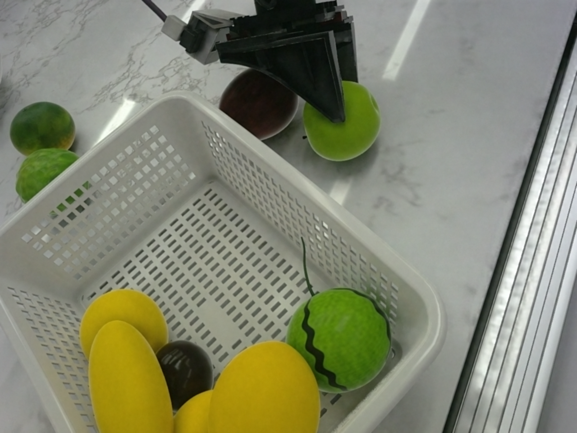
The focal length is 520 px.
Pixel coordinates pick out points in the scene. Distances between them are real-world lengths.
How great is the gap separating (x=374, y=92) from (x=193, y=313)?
0.301m

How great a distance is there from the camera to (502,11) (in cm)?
57.6

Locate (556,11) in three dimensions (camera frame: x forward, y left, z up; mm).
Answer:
(555, -285, 217)

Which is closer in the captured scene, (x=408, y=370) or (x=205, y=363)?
(x=408, y=370)

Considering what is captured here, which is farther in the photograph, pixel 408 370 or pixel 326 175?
pixel 326 175

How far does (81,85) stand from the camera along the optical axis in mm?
718

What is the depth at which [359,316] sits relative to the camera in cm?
36.7

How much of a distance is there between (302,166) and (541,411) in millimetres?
309

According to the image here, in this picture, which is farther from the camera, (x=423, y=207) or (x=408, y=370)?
(x=423, y=207)

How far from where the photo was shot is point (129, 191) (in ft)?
1.710

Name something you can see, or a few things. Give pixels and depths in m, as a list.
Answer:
- green striped fake watermelon [345, 360]: 0.358 m
- white plastic basket [417, 333]: 0.360 m
- long yellow fake fruit [128, 380]: 0.359 m

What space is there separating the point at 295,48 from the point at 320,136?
82 millimetres

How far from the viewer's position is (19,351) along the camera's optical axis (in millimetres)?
401

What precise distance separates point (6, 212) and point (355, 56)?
1.488 feet

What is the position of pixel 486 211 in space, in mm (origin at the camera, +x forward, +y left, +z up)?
(467, -177, 4)

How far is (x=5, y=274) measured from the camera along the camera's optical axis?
1.546 feet

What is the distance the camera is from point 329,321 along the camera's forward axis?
0.365m

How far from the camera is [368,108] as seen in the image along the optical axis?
1.580ft
